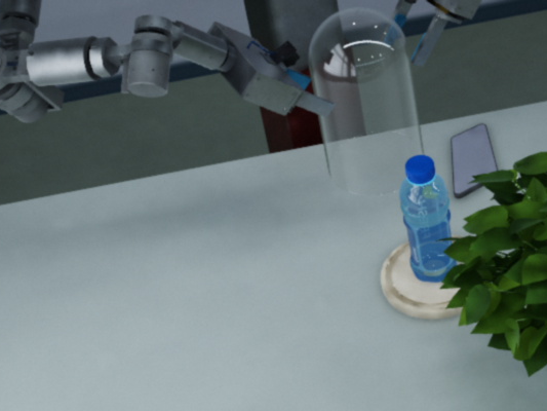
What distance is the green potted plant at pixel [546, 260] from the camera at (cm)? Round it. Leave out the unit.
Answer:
232
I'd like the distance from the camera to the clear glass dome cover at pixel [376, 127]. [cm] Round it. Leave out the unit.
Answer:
260
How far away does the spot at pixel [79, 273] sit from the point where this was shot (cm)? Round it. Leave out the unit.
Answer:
284
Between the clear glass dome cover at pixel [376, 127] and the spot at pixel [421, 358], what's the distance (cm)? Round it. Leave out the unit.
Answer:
34
